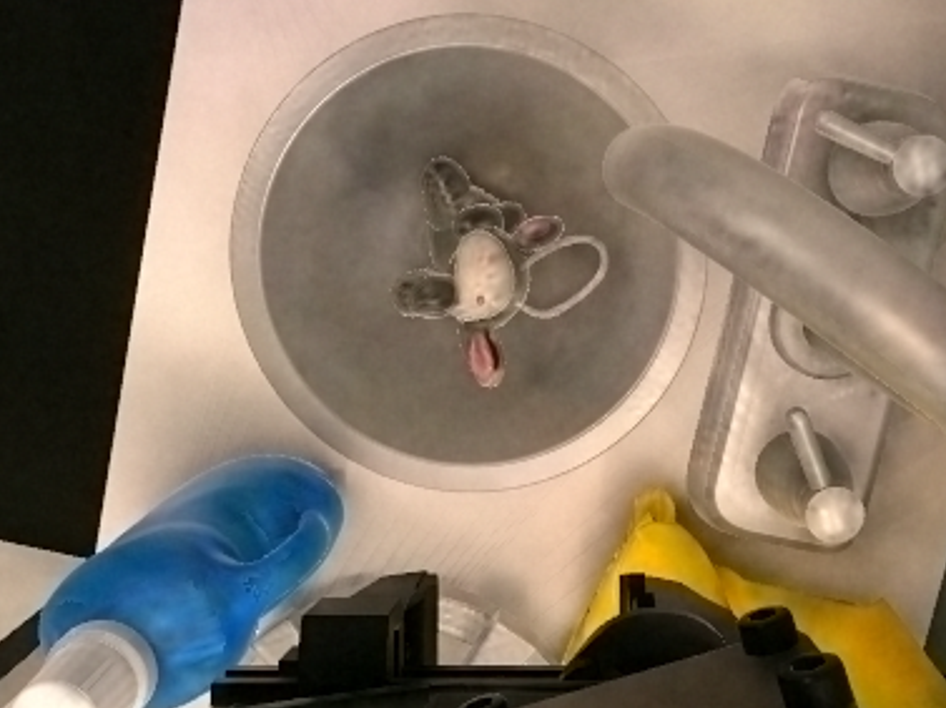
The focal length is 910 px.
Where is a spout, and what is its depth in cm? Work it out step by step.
Pixel: (766, 229)
Endpoints: (794, 318), (863, 226)
Apparent size = √((863 - 794)² + (318 - 226)²) = 115 px
True size ≈ 1.9 cm
Depth = focal length · true size / apparent size = 910 · 1.9 / 115 = 15.0 cm
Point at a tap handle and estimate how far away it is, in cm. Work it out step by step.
Pixel: (824, 480)
Endpoints: (775, 512), (842, 454)
Apparent size = √((842 - 775)² + (512 - 454)²) = 89 px
True size ≈ 2.7 cm
Depth = focal length · true size / apparent size = 910 · 2.7 / 89 = 27.6 cm
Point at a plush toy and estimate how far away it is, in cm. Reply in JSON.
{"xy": [478, 244], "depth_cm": 31.3}
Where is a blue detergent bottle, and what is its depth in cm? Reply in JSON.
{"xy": [191, 543], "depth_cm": 23.9}
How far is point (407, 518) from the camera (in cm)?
32.1
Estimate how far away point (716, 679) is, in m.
0.069
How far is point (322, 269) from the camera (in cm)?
34.5
